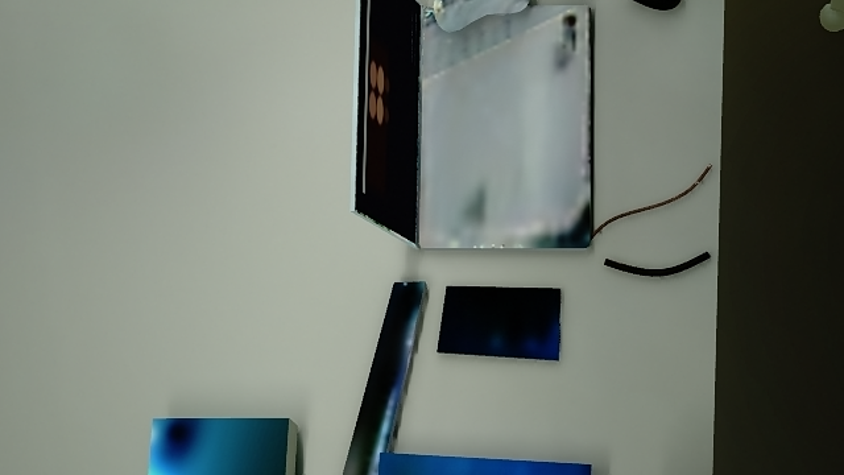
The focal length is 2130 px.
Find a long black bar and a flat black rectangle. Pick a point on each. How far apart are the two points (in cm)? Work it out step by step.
Long black bar: pixel (380, 400), depth ≈ 288.7 cm
Flat black rectangle: pixel (496, 312), depth ≈ 291.5 cm
Offset across the image ≈ 19.8 cm
Depth offset = 291.5 - 288.7 = 2.8 cm
Total distance = sqrt(offset across the image^2 + depth offset^2) = sqrt(19.8^2 + 2.8^2) = 20.0 cm
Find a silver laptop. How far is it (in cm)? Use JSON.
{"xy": [430, 147], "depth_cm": 296.5}
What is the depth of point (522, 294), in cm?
291.6
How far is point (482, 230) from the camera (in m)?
2.93
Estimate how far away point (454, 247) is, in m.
2.93
